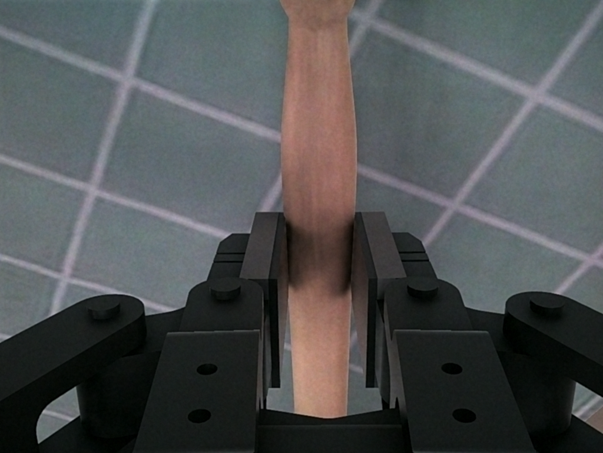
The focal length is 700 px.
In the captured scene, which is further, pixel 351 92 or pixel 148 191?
pixel 148 191

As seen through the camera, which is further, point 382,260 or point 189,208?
point 189,208

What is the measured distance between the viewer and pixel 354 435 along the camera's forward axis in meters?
0.080

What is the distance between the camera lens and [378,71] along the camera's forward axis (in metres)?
0.167

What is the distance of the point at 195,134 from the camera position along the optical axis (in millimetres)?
181

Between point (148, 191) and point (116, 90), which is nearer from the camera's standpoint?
point (116, 90)

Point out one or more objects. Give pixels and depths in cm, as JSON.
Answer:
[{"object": "wooden drumstick", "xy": [322, 380], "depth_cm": 17.9}]

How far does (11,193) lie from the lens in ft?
0.642

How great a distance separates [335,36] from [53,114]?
0.093 metres

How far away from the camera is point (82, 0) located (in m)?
0.158

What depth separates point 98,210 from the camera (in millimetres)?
199

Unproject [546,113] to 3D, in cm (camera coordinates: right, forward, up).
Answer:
(6.1, 17.3, 2.8)

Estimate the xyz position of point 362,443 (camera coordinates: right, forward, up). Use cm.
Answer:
(0.7, 7.9, -2.5)

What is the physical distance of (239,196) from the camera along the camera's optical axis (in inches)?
7.62

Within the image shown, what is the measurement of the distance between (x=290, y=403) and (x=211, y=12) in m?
0.149

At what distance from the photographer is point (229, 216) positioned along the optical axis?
198mm

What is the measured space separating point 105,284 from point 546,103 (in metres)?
0.138

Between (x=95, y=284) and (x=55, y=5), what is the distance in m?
0.090
